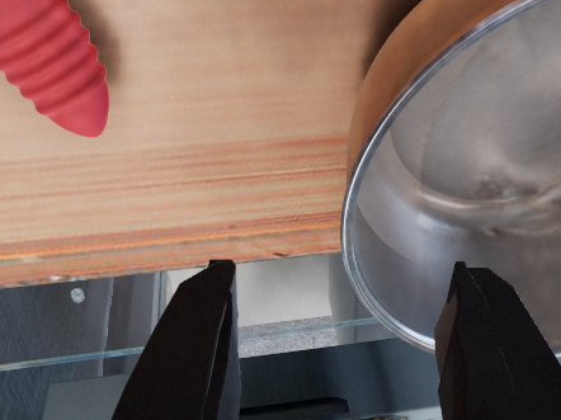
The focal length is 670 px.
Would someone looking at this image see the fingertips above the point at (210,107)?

no

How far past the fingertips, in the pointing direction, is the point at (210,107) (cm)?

approx. 6.5 centimeters

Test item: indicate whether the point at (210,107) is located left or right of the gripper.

left

